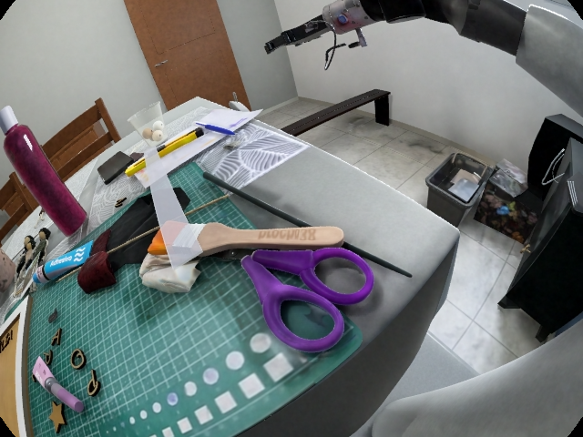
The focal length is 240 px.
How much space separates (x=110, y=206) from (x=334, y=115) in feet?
4.825

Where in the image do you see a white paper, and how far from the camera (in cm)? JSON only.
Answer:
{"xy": [175, 156], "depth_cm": 34.0}

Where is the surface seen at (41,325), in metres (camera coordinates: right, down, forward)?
(-0.296, 0.126, 0.156)

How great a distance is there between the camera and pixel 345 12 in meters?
0.248

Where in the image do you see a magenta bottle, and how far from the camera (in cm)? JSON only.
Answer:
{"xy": [37, 177], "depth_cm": 20.3}

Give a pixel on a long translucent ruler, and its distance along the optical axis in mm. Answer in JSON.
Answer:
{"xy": [168, 218], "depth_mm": 194}

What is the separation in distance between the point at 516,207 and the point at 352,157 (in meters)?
1.126

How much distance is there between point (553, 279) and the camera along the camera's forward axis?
46.1cm

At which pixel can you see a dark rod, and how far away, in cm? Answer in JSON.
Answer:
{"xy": [214, 178], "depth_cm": 24.3}

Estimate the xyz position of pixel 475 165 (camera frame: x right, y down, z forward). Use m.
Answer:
(1.039, -0.302, 1.078)

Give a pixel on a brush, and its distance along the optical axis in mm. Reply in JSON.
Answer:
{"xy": [213, 235], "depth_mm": 176}

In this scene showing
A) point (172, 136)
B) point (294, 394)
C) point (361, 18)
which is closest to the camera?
point (294, 394)

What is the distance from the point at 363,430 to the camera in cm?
40.6

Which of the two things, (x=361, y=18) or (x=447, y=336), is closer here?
(x=361, y=18)

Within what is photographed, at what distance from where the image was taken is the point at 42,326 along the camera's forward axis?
0.507 ft

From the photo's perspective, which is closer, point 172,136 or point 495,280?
point 172,136

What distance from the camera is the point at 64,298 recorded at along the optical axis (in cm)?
18.0

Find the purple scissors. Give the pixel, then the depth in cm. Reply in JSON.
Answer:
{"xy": [266, 291], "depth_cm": 13.6}

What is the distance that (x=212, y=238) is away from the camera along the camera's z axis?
17.3 centimetres

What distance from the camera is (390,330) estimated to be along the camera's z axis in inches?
4.97

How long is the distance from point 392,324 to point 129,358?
0.178 meters

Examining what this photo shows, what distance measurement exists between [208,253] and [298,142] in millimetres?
178

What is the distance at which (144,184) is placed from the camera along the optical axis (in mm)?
295
